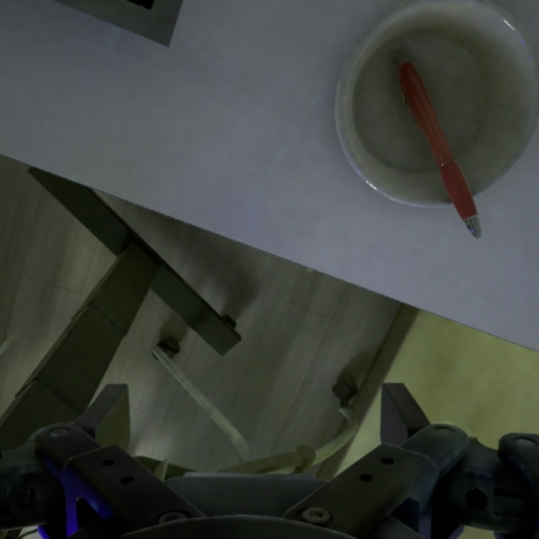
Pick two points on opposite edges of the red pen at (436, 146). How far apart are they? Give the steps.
Physical span ≈ 13.9 cm
Endpoints: (395, 51), (477, 238)
Span in pixels = √((477 − 395)² + (238 − 51)²) = 204 px
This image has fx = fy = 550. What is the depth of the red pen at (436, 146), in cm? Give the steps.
Depth = focal length × physical span / span in pixels = 550 × 13.9 / 204 = 37.5 cm
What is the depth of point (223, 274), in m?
1.354
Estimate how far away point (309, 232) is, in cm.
43.6
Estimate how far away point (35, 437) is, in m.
0.140
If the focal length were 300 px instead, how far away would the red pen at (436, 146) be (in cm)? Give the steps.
Depth = focal length × physical span / span in pixels = 300 × 13.9 / 204 = 20.4 cm
